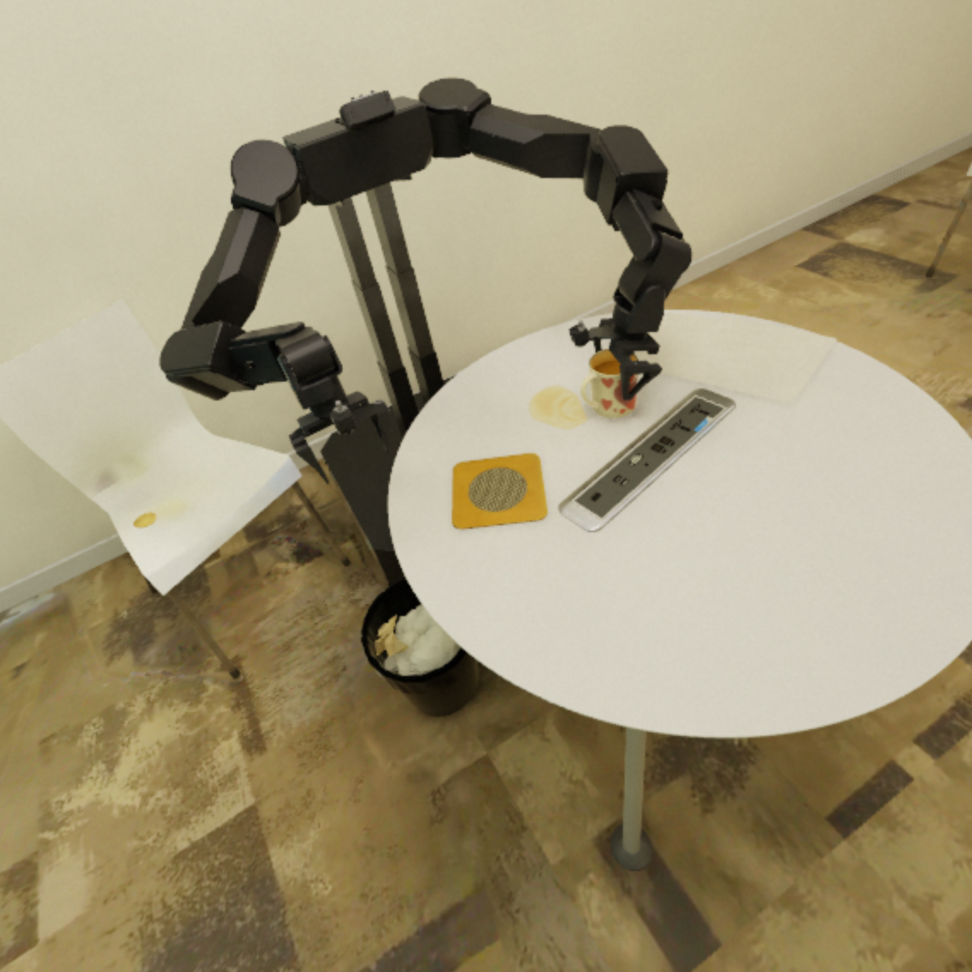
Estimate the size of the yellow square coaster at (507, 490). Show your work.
Real size: about 15.3 cm
Edge pixels: (452, 496), (543, 486)
Size in the image = sqrt((543 - 452)^2 + (496 - 486)^2) = 92 px
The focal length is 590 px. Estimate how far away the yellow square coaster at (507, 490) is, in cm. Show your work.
Distance from the camera = focal length * real size / size in the image = 590 * 15.3 / 92 = 98.1 cm
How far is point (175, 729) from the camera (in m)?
1.573
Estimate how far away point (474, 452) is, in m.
1.070
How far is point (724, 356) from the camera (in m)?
1.123
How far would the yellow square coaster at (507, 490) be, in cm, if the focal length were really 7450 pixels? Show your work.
Distance from the camera = focal length * real size / size in the image = 7450 * 15.3 / 92 = 1239.0 cm
